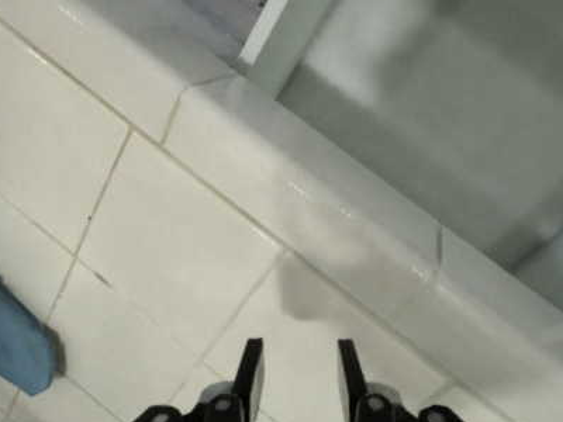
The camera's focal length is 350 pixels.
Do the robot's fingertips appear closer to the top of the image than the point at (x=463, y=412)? Yes.
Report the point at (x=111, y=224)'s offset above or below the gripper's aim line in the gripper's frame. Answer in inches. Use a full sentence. In the gripper frame, the vertical correction needed to align with the point at (x=111, y=224) is 1.8 inches up.
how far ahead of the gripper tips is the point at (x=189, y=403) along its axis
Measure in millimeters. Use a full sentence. The approach depth from the fingertips to the point at (x=189, y=403) is about 76 millimeters.
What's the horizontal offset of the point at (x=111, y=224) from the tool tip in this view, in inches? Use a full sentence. The horizontal offset in the image from the tool tip to the point at (x=111, y=224) is 4.8 inches to the left.
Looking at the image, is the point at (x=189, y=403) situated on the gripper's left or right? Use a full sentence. To line up with the point at (x=189, y=403), the gripper must shift left.
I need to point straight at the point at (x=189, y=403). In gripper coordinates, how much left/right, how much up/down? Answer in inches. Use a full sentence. To center the point at (x=189, y=403) on the tool axis, the gripper moves 3.1 inches to the left and 3.4 inches down.
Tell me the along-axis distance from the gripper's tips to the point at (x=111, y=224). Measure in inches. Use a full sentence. In the pointing direction, the distance still to close between the jaws and the point at (x=111, y=224) is 2.6 inches.
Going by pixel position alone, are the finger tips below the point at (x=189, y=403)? No.
